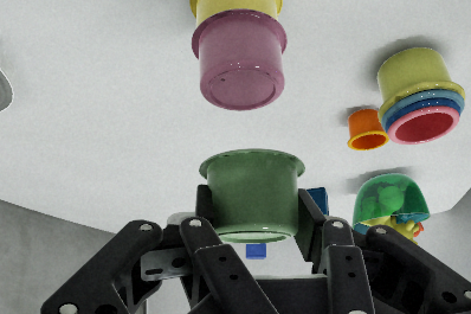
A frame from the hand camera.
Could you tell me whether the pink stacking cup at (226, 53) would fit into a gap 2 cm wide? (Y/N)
N
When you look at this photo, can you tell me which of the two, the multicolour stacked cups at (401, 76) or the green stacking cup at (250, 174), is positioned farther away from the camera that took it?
The multicolour stacked cups
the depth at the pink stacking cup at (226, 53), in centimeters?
16.6 cm
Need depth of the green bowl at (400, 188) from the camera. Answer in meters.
0.480 m
